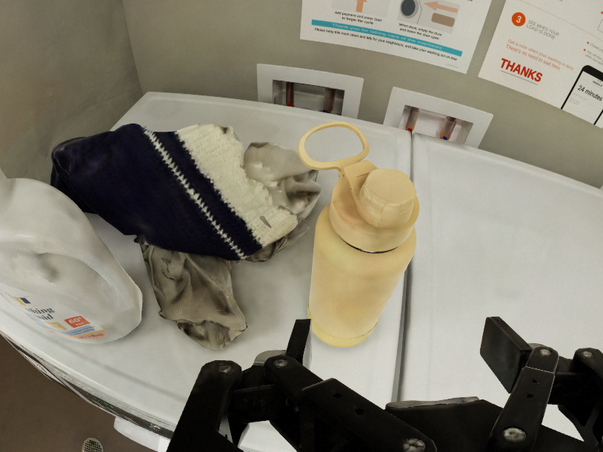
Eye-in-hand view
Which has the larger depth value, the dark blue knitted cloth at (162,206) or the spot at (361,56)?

I think the spot at (361,56).

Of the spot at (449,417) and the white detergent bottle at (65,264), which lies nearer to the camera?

Closer: the spot at (449,417)

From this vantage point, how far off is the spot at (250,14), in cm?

Roughly 69.7 centimeters from the viewpoint.

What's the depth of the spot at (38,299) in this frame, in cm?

28.8 centimeters.

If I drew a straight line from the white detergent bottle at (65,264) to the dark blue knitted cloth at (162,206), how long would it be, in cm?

~15.2 centimeters

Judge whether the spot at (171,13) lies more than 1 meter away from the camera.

no

